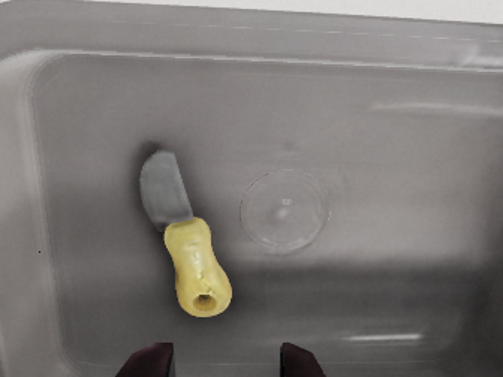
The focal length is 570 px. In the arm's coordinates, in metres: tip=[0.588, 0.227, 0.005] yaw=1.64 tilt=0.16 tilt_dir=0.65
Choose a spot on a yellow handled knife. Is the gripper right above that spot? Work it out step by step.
Yellow handled knife: at (207, 298)
Spot straight below the gripper: (217, 232)
Offset right in the image ≈ -0.006 m
Offset up in the image ≈ -0.027 m
Image right, in the arm's axes = (cos(yaw), sin(yaw)) = (cos(1.64), sin(1.64)) = (-0.069, 0.998)
Image up, in the arm's axes = (-sin(yaw), cos(yaw)) = (-0.998, -0.069)
Move = offset right × image right + offset up × image up = -0.006 × (-0.069, 0.998) + (-0.027) × (-0.998, -0.069) = (0.027, -0.004) m
Target = tip + move = (0.588, 0.227) + (0.027, -0.004) = (0.615, 0.223) m
Distance to move = √(0.027² + (-0.004)²) = 0.027 m
Lined up (within 0.02 m)? 0.027 ≥ 0.02, so no
